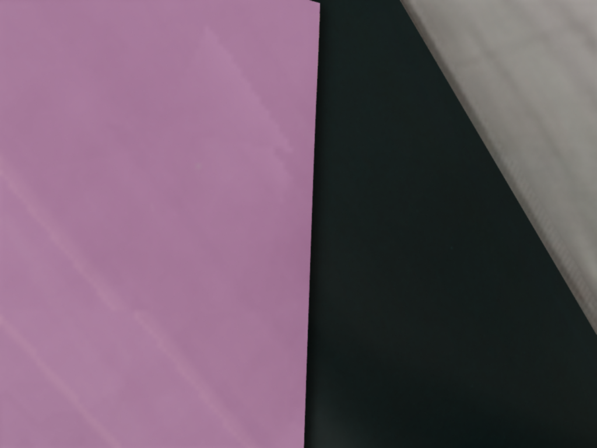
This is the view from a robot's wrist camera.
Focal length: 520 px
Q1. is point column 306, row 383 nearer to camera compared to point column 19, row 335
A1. Nope

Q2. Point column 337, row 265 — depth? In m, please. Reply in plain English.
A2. In this image, the depth of point column 337, row 265 is roughly 0.217 m.

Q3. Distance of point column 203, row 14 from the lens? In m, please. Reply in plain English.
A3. Along the camera's viewing axis, point column 203, row 14 is 0.193 m out.

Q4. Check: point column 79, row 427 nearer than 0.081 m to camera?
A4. Nope

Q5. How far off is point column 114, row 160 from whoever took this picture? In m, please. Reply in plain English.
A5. Seen from the camera, point column 114, row 160 lies at a depth of 0.177 m.

